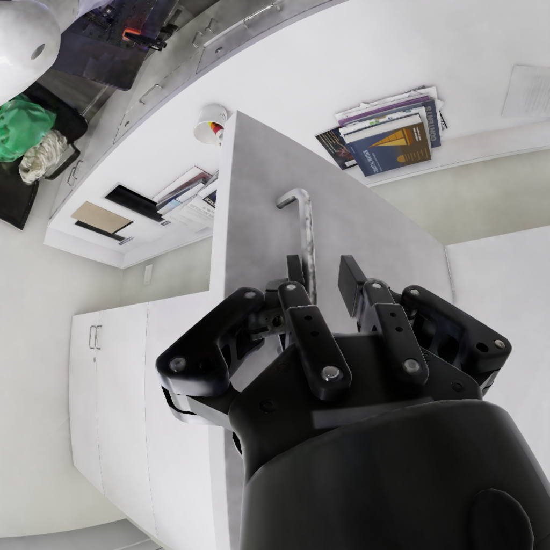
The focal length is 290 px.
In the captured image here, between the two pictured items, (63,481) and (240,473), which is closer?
(240,473)

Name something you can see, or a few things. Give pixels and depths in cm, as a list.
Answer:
- thick book (374, 157): 80.3 cm
- cabinet door (119, 327): 100.3 cm

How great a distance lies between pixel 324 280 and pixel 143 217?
1326 millimetres

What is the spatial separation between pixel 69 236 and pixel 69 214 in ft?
0.937

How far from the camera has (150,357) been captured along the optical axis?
2.780 ft

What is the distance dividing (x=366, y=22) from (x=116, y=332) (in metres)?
1.287

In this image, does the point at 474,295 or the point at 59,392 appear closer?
the point at 474,295

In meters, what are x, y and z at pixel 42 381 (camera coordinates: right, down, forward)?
(-1.281, 0.586, 1.124)

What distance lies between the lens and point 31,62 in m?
0.144

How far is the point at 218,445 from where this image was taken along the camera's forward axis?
13.5 centimetres

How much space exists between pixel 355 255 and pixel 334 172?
8.6cm

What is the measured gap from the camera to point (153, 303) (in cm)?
89.8

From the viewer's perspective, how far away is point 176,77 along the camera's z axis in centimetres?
69.7

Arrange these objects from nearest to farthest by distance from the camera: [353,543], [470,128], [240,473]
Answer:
[353,543], [240,473], [470,128]

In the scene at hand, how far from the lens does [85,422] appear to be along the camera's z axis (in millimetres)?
1061

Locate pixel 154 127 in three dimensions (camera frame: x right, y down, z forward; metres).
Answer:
(-0.372, -0.459, 0.749)

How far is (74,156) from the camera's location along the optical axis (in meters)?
1.123

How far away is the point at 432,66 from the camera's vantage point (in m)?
0.519
